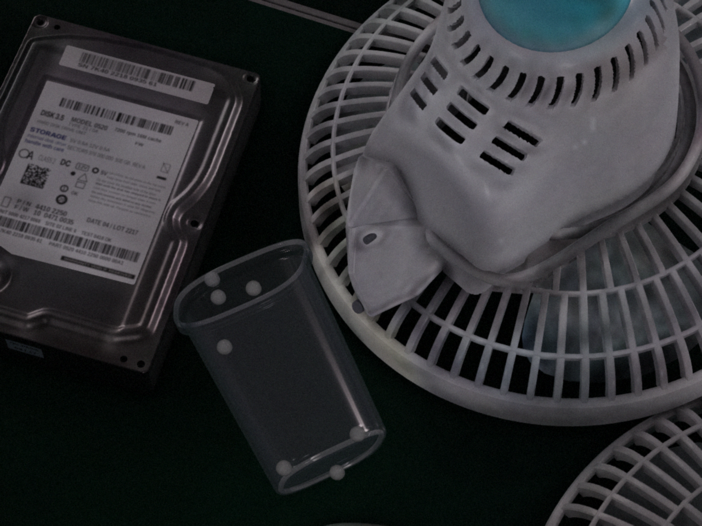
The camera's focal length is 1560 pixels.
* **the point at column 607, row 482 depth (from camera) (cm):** 61.1
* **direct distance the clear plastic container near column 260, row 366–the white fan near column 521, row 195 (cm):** 11.5
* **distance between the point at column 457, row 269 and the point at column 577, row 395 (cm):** 9.2
